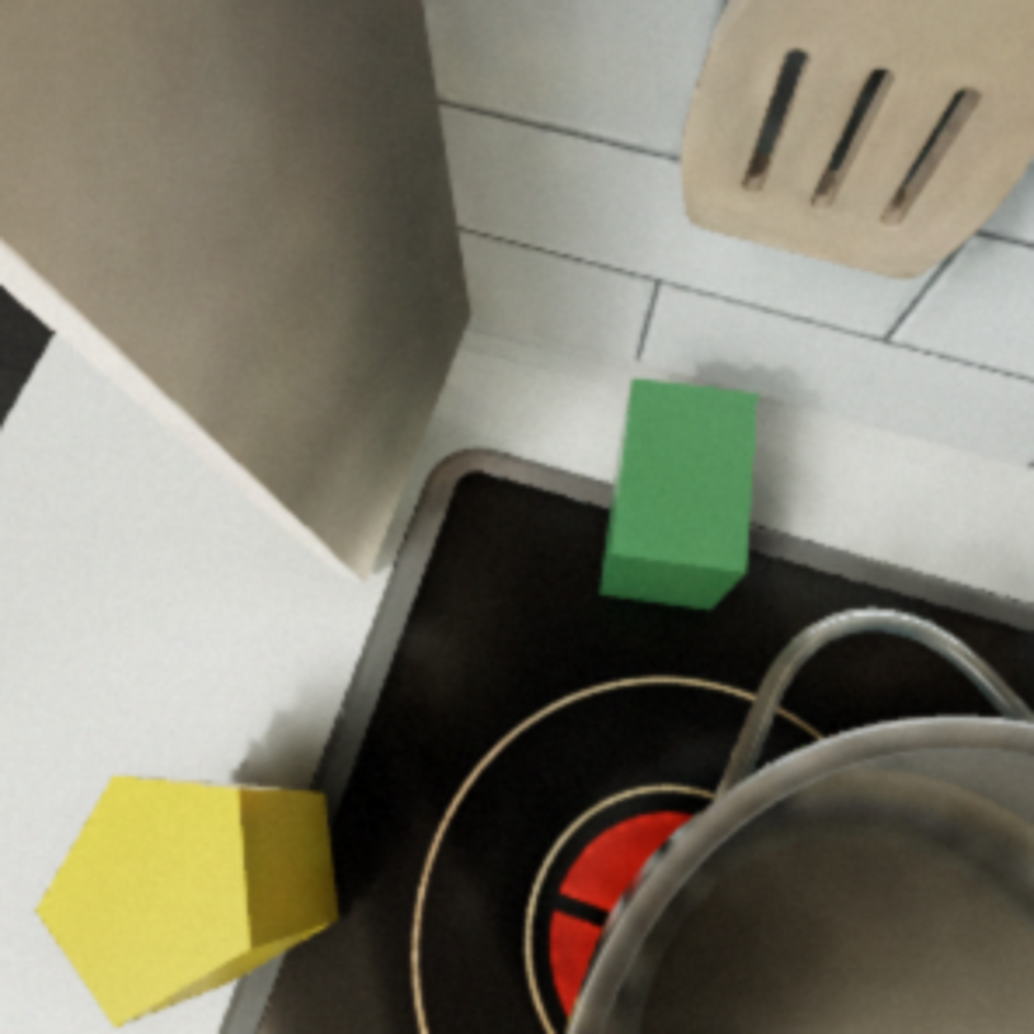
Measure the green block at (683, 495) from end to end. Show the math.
Actual size ~ 5.0 cm
Edge pixels: (670, 605), (697, 386)
Size in pixels = sqrt((697 - 670)**2 + (605 - 386)**2) = 221 px
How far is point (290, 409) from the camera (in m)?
0.130
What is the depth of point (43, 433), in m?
0.215
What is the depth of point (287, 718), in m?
0.191
